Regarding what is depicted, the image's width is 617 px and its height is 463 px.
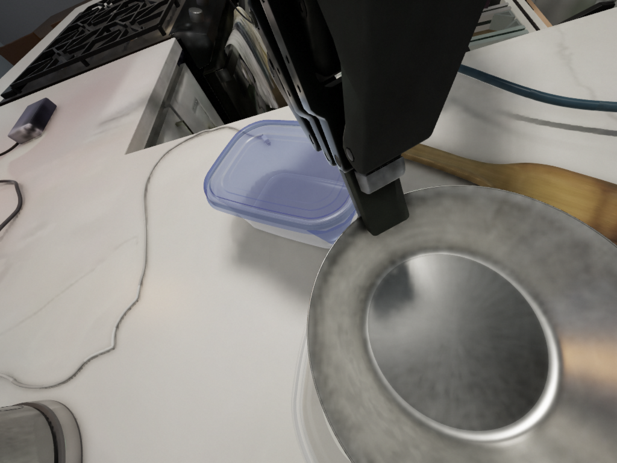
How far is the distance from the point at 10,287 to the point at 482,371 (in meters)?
0.571

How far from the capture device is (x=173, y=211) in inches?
13.41

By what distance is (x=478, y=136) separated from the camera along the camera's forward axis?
0.889 feet

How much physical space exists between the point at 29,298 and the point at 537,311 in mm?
542

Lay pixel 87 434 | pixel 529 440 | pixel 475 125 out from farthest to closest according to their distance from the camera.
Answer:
pixel 475 125, pixel 87 434, pixel 529 440

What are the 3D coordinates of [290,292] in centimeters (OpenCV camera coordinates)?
(-1.8, 6.1, 23.9)

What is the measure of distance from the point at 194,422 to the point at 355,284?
196mm

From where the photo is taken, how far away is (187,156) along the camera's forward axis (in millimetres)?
398

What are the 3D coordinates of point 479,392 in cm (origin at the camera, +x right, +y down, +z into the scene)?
(7.6, 7.2, 10.7)

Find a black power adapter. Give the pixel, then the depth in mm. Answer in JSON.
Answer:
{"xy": [28, 129], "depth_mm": 587}

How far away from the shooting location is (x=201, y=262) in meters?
0.285

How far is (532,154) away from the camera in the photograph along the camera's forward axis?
0.244 m

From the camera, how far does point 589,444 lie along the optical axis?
0.088 m

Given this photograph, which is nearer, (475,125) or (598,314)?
(598,314)

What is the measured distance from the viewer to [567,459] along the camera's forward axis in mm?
88

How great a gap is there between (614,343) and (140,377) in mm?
333

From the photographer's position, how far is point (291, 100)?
0.102 m

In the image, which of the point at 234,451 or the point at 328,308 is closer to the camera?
the point at 328,308
